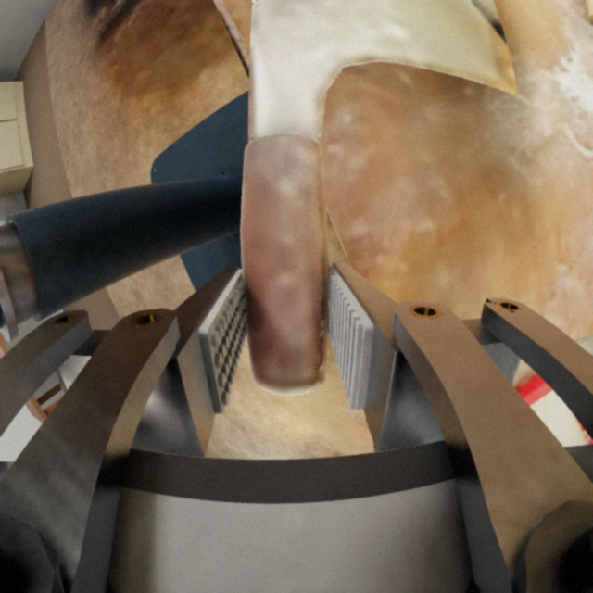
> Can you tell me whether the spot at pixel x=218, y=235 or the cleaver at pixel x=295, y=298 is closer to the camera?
the cleaver at pixel x=295, y=298
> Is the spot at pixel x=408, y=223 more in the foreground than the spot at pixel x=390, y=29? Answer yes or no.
no
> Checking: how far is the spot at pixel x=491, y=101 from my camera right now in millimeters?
103 millimeters
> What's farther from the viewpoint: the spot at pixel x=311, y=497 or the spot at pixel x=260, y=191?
the spot at pixel x=260, y=191
